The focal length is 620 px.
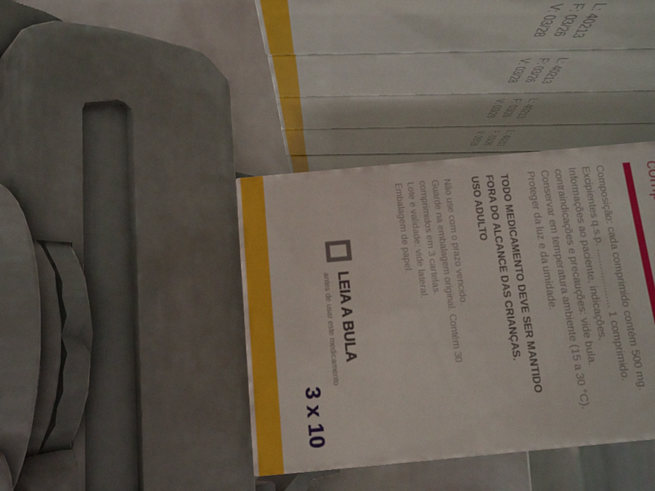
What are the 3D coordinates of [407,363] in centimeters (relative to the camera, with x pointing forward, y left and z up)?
(14.1, -1.8, -2.7)

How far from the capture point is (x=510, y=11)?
5.08 inches

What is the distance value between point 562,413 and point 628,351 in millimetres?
21

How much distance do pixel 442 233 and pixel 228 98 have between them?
10.5cm

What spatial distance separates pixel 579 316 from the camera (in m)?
0.143

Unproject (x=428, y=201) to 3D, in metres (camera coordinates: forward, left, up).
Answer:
(0.149, -0.025, 0.011)

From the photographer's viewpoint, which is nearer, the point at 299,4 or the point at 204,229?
the point at 299,4

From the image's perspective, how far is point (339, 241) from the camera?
0.148 meters

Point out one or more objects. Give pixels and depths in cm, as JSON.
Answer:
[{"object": "white medicine box", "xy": [428, 302], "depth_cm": 14.4}]

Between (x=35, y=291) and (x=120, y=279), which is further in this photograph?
(x=120, y=279)

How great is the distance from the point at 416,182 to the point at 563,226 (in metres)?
0.037

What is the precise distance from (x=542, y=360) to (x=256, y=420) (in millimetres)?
67

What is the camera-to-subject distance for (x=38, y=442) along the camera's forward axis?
14.6cm

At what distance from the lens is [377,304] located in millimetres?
144

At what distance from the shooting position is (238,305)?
20.0cm

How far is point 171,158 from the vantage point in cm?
19.3

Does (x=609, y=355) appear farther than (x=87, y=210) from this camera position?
No

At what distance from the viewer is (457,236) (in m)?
0.148
